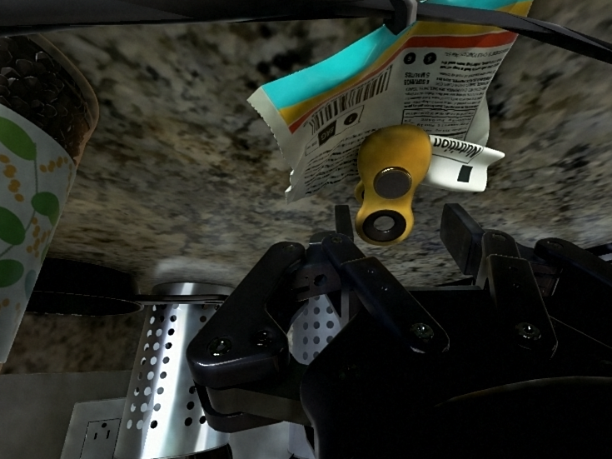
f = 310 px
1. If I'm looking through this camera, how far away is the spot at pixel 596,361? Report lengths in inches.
2.6 in
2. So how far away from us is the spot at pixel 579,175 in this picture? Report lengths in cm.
16.5 cm
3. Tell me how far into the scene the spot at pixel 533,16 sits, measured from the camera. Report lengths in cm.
9.0 cm
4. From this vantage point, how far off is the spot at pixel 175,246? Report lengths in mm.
290 mm
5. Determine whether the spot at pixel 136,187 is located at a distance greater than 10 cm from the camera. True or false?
true
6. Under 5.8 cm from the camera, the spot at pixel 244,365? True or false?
false
